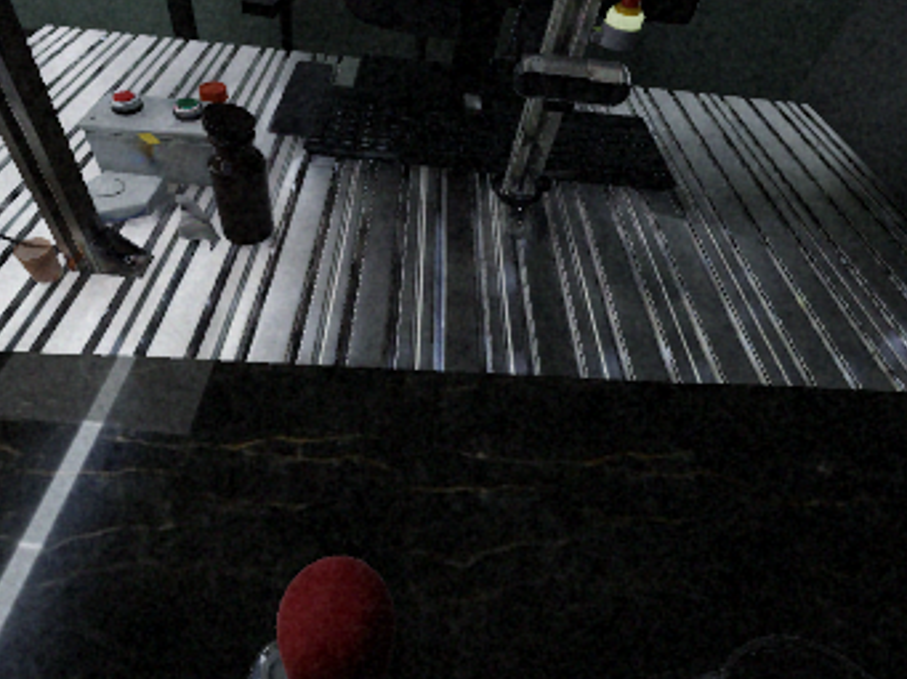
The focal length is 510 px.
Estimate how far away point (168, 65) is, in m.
0.756
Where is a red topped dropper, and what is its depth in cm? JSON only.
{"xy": [323, 640], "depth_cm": 5.5}
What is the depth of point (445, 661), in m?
0.285
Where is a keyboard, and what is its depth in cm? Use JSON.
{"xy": [347, 126], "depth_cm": 61.6}
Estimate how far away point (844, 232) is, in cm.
57.9
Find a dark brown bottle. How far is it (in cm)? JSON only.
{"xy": [243, 187], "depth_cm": 44.4}
